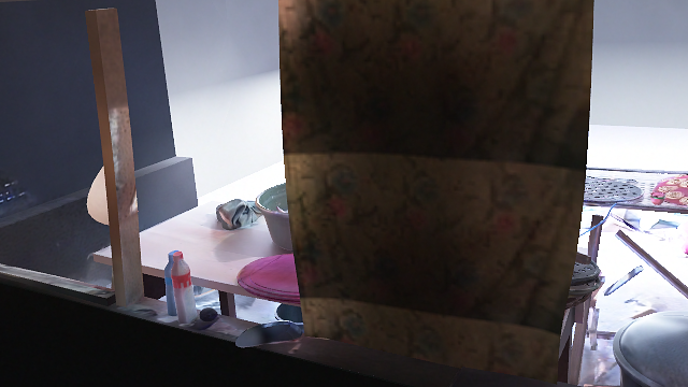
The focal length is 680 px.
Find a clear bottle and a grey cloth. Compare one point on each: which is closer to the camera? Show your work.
Clear bottle: pixel (186, 310), depth ≈ 216.6 cm
Grey cloth: pixel (241, 214), depth ≈ 278.4 cm
Compare the depths: 216.6 < 278.4
Answer: clear bottle
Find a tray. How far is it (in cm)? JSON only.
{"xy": [600, 185], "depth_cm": 305.6}
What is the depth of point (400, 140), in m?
1.76
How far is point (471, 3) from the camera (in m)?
1.53
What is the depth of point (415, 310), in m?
1.90
